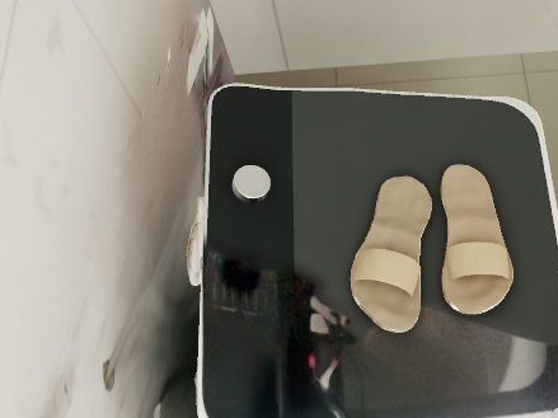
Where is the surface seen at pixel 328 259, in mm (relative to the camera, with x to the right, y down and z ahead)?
(79, 81, 1196)

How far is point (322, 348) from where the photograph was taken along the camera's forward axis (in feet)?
3.73

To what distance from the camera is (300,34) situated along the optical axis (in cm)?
229.8

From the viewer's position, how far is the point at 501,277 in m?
1.17

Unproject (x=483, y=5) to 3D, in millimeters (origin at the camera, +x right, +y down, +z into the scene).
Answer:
(598, -595, 2166)

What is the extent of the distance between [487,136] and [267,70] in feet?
4.24

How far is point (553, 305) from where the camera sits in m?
1.17

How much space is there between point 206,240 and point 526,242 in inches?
20.30

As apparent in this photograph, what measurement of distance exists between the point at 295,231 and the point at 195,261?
16.5 centimetres

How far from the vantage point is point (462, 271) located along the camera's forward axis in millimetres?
1152

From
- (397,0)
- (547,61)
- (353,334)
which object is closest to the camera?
(353,334)

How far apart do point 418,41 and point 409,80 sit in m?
0.13

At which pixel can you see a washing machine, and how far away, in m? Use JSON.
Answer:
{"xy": [235, 337], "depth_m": 1.123}

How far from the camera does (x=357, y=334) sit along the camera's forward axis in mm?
1144

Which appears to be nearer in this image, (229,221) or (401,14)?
(229,221)

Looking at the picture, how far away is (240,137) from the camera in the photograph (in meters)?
1.26

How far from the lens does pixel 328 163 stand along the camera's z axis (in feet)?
4.16

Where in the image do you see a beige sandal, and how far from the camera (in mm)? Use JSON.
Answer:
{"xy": [484, 253], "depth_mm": 1152}
